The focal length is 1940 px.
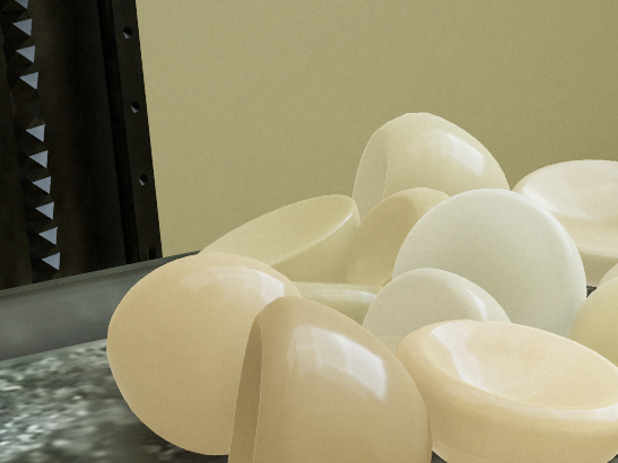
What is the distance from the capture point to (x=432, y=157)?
0.467 m

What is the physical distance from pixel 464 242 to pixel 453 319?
38 mm

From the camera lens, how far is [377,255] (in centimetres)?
45.3

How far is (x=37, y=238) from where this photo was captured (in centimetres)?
100.4

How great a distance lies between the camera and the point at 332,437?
0.323m

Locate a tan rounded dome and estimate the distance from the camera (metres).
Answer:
(366, 456), 0.326 metres

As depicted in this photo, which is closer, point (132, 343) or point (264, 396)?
point (264, 396)

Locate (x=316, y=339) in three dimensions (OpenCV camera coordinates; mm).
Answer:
(1, 18, 330)

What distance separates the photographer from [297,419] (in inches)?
12.64

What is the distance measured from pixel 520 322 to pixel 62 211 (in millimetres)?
667

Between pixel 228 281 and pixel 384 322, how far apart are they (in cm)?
3.3

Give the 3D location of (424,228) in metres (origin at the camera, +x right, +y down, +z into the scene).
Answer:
(0.025, -0.001, 0.418)

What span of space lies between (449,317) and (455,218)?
41 millimetres

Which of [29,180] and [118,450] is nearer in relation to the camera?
[118,450]

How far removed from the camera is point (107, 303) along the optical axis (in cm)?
47.5

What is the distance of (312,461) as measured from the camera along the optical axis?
0.321m

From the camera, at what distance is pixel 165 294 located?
1.261 ft

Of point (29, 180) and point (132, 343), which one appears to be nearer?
point (132, 343)
